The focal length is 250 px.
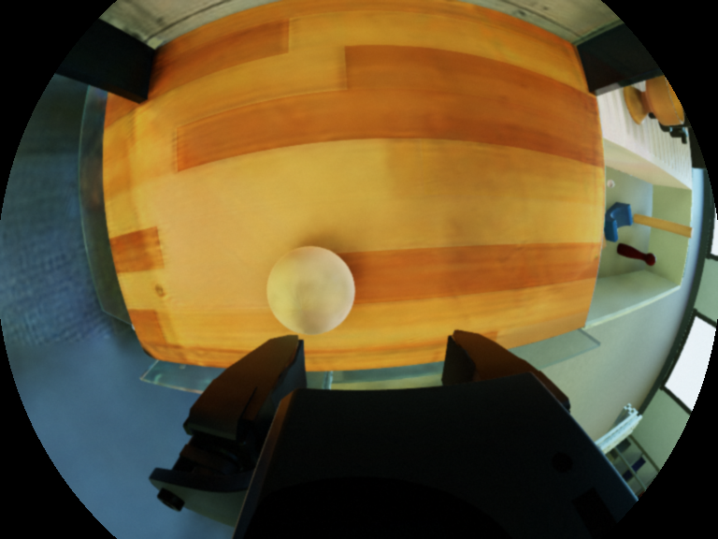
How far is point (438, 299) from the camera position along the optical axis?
143 mm

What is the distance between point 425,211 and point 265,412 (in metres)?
0.117

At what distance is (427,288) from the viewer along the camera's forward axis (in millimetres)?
140

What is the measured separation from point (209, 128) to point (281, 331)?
0.131 metres

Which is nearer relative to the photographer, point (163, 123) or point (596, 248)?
point (163, 123)

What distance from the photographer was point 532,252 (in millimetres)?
135

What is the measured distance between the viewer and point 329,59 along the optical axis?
0.333 feet

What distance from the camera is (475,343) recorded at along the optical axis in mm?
73

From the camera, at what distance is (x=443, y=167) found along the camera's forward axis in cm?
12.1

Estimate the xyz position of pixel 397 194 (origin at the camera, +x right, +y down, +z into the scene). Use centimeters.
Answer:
(2.0, -3.9, 12.5)

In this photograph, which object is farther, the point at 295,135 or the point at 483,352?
the point at 295,135

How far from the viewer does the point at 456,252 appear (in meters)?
0.135

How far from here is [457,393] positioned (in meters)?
0.020

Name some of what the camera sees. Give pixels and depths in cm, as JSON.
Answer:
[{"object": "pale wooden ball", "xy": [299, 300], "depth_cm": 9.6}, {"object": "wooden cylindrical stick", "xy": [637, 217], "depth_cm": 20.8}, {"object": "dark red pin", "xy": [623, 250], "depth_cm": 21.7}]

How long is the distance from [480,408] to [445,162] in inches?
5.07

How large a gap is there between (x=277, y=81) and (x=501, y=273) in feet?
0.570

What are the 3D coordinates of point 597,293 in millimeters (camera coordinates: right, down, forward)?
(290, 29, 204)

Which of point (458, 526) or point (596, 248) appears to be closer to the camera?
point (458, 526)
